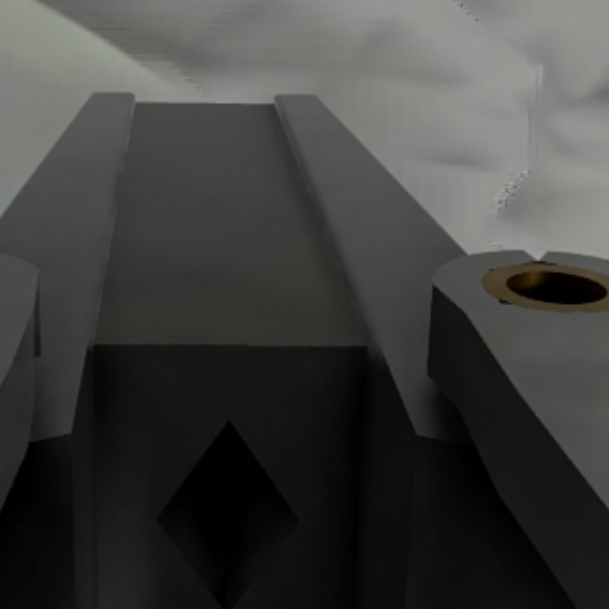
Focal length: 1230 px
Say the depth of the spot at 288,108. [centimeters] No need to be exact. Write numbers in words. Answer: eleven centimetres
whats closer to the camera the spot at 14,104 or the spot at 482,493 Answer: the spot at 482,493
Find the depth of the spot at 491,205. [centimeters] No need to be exact. Write numbers in words. Answer: nineteen centimetres
how far away is the spot at 14,104 from the spot at 393,66
[centimeters] No need to be exact. Write numbers in words. Answer: six centimetres
What is the distance between the camera and the spot at 312,470 in centimeters? No need to be exact. Write numbers in words. Answer: six centimetres
Work out how far the spot at 140,119 is from the camera's viewpoint. [centimeters] No need to be exact. Write numbers in words. Answer: eleven centimetres
What's the camera depth reading for the spot at 393,66 in centimeters? No need to be exact. Write numbers in words. Answer: nineteen centimetres
